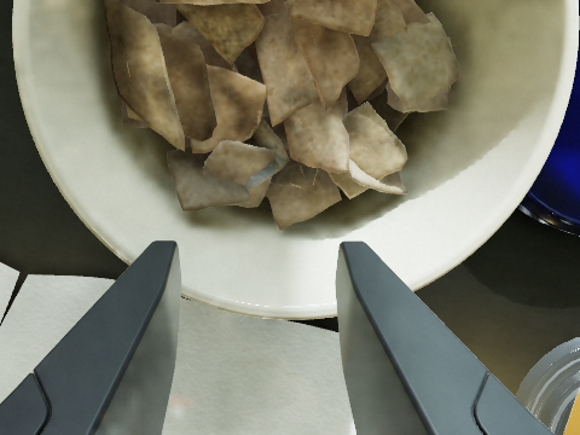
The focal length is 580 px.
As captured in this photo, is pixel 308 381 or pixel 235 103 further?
pixel 308 381

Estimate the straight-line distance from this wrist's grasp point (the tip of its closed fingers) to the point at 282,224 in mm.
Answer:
54

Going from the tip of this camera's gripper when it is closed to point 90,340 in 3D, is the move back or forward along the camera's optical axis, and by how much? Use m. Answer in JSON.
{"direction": "back", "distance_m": 0.030}

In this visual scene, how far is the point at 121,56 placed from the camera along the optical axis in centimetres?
13.4

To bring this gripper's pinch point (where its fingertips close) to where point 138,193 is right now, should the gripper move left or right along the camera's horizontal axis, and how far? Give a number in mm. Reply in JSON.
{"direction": "left", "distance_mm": 31}

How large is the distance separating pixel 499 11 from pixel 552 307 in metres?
0.108

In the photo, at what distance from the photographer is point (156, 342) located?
8.0cm

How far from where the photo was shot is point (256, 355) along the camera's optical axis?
0.194 m

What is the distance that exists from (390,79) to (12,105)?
11.5 centimetres

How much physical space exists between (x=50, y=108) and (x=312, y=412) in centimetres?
13.3

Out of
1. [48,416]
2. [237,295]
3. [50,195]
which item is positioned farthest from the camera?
[50,195]

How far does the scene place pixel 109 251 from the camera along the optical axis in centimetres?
18.7

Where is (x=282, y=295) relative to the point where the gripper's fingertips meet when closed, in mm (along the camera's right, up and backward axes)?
(4, -9, -29)

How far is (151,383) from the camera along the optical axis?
8.0cm

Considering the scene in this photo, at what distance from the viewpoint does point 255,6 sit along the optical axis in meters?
0.138

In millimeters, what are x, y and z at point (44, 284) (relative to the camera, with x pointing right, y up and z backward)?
(-79, -22, -184)

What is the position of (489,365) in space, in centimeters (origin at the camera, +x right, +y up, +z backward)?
(6.8, -5.0, -20.3)

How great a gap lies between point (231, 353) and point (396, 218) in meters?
0.078

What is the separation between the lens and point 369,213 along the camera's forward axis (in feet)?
0.517

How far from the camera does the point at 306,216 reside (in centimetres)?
15.5

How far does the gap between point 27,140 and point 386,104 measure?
0.111 meters

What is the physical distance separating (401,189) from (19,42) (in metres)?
0.095

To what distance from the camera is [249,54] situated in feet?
0.486

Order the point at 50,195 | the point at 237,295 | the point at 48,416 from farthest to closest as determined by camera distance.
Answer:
the point at 50,195
the point at 237,295
the point at 48,416

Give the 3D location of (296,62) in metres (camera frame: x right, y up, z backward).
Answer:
(0.002, 0.038, -0.142)

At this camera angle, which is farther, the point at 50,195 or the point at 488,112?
the point at 50,195

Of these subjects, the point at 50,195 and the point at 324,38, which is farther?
the point at 50,195
